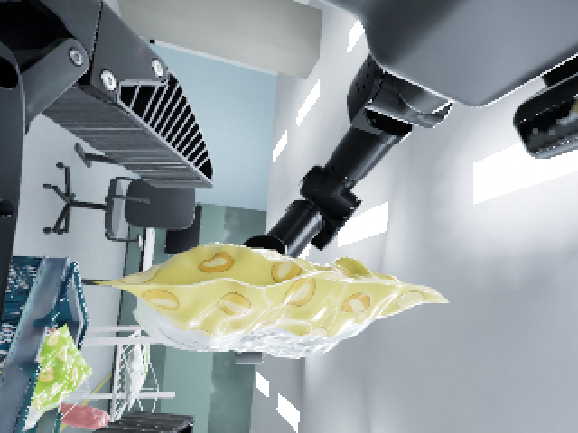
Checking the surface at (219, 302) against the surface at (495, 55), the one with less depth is the surface at (219, 302).
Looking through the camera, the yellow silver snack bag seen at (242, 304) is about 22.5 cm away.
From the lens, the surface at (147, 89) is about 14.5 cm away.
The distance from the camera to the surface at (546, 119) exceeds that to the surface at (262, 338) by 14.1 cm.
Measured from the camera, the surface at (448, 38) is 40.5 cm away.
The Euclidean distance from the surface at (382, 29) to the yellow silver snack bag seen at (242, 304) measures 34.8 cm.
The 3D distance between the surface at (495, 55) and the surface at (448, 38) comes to 5.4 cm.
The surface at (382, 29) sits 44.0 cm from the camera.
